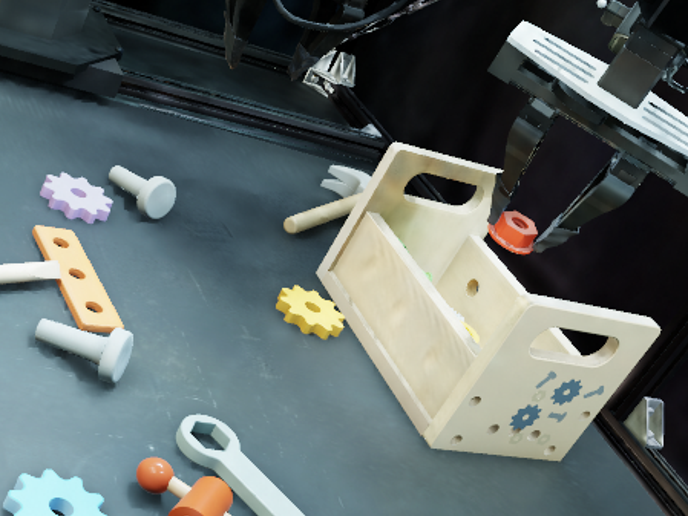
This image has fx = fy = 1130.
> please estimate depth for the grey bolt at pixel [91, 348]
65.8 cm
> What distance separates the toolbox at pixel [511, 389] from the camera?
77.9 cm
> What's the z-distance of the turquoise gear at pixel [31, 504] from the camera?
53.7 cm
> Say whether the spot at pixel [331, 486] sits closer to the lens than the spot at pixel [302, 280] does. Yes or no?
yes
> How far from the camera would you say the spot at pixel [445, 8] is?
122.5 cm
> I need to know: is the spot at pixel [242, 463] nearer the camera than the spot at pixel [546, 386] is? Yes or no?
yes
